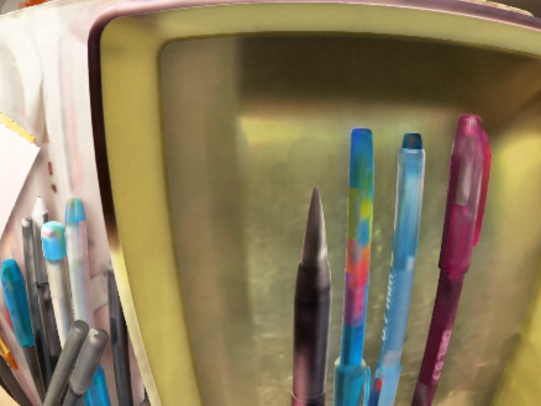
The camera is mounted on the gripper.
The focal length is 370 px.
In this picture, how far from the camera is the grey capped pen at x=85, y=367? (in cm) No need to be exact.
14 centimetres
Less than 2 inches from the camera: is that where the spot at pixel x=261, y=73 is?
No
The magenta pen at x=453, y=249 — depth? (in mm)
120 millimetres
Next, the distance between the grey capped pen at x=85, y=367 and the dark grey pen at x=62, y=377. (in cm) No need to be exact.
2 centimetres
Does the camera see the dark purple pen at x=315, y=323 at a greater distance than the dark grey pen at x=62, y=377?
No
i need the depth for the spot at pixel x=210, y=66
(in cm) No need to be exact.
12 centimetres
